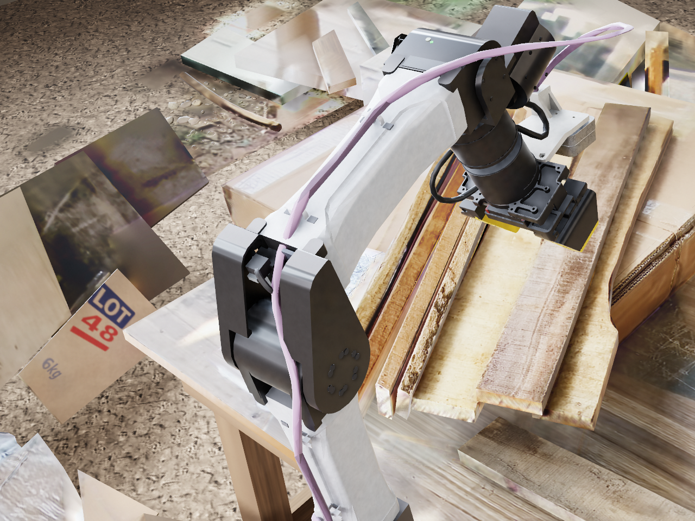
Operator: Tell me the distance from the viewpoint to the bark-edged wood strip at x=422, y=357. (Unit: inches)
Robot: 39
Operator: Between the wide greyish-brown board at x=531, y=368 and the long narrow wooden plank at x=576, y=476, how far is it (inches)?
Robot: 5
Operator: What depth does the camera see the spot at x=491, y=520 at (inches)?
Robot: 38
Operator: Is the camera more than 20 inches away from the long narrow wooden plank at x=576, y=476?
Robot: yes
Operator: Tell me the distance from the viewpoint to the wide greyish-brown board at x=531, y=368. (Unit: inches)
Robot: 38
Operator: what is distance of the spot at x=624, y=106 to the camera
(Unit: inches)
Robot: 56
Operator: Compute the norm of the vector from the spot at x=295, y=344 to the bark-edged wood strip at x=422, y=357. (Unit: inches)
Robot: 16
